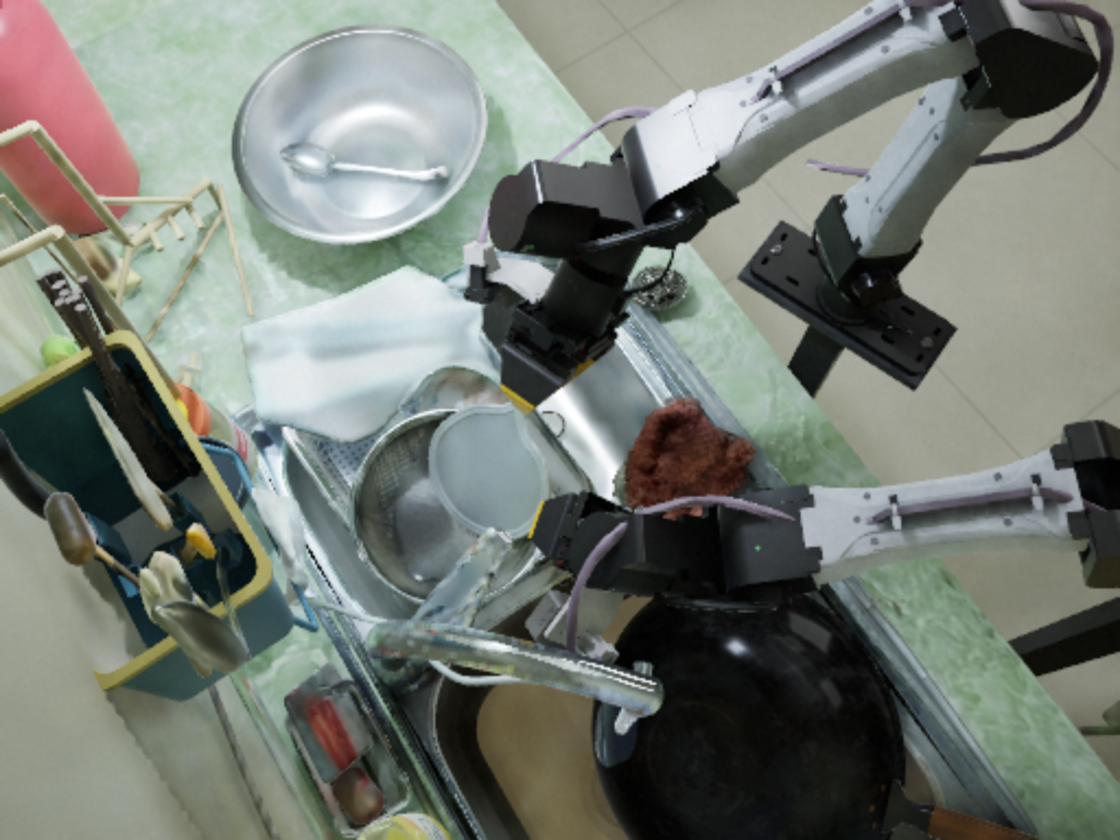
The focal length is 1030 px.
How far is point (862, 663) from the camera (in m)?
0.92
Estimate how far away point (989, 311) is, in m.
1.96
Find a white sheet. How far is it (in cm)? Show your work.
Pixel: (362, 335)
Edge pixels: (253, 402), (483, 317)
Size in pixels = √((483 - 253)² + (402 - 317)²) = 245 px
Physical size ≈ 23.8 cm
Distance from the camera = focal length · physical size / size in pixels = 1030 · 23.8 / 245 = 100.1 cm
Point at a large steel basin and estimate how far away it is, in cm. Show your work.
Pixel: (392, 97)
Edge pixels: (231, 133), (487, 133)
Size in pixels = 487 - 231 = 256 px
Physical size ≈ 25.9 cm
Distance from the camera = focal length · physical size / size in pixels = 1030 · 25.9 / 256 = 104.2 cm
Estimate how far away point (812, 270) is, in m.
1.04
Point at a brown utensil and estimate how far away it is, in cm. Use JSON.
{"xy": [71, 539], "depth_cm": 53.9}
